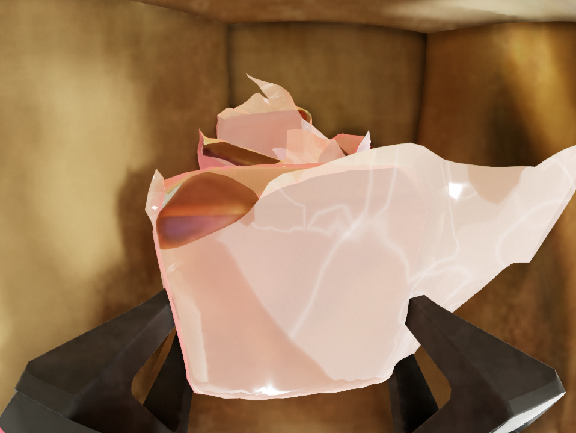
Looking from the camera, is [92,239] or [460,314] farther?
[460,314]

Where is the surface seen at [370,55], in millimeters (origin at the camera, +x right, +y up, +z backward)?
(61, 121, -185)

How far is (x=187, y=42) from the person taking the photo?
5.24 inches

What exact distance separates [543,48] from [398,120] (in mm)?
149

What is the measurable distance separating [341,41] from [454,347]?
0.679 feet

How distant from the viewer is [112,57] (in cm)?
8.0

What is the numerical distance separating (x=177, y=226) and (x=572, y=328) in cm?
11.8

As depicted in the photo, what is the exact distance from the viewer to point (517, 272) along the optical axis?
85 mm

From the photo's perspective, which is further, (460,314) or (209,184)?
(460,314)

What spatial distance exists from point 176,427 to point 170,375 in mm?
19

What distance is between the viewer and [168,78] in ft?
0.403

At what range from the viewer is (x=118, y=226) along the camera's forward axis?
0.099 m

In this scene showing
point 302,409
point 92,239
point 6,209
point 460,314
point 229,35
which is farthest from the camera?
point 229,35

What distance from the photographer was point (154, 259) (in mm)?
127

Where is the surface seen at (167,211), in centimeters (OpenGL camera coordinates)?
(-2.9, 0.1, -6.6)

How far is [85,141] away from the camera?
0.076m

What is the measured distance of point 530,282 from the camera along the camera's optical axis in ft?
0.252

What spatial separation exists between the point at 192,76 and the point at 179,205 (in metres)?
0.116

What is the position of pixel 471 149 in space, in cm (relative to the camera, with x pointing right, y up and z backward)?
(9.6, 3.5, -12.6)

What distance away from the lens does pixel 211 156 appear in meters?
0.164

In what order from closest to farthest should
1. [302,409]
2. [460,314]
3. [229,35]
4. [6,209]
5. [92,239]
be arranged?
[6,209]
[92,239]
[302,409]
[460,314]
[229,35]

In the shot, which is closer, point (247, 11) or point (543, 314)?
point (543, 314)

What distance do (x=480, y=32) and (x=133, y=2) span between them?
0.530 feet
